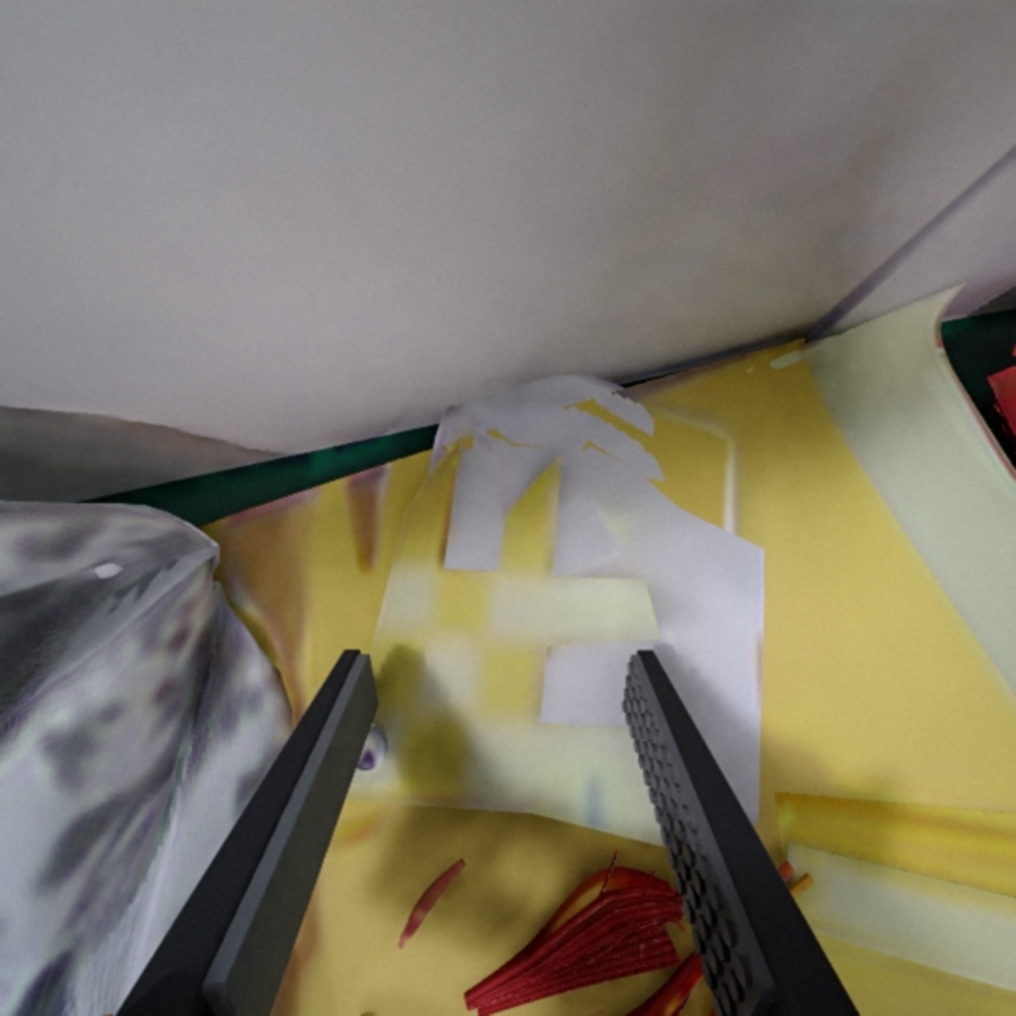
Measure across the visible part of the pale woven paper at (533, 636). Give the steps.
Actual size ≈ 11.2 cm
Endpoints: (507, 811), (561, 455)
Apparent size = sqrt((561 - 507)^2 + (811 - 455)^2) = 360 px
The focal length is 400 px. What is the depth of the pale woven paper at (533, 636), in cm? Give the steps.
Distance = focal length * actual size / apparent size = 400 * 11.2 / 360 = 12.4 cm
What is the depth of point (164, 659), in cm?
10.3
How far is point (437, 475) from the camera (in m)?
0.143
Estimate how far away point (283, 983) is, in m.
0.104
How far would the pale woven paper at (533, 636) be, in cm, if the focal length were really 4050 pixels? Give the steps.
Distance = focal length * actual size / apparent size = 4050 * 11.2 / 360 = 126.0 cm
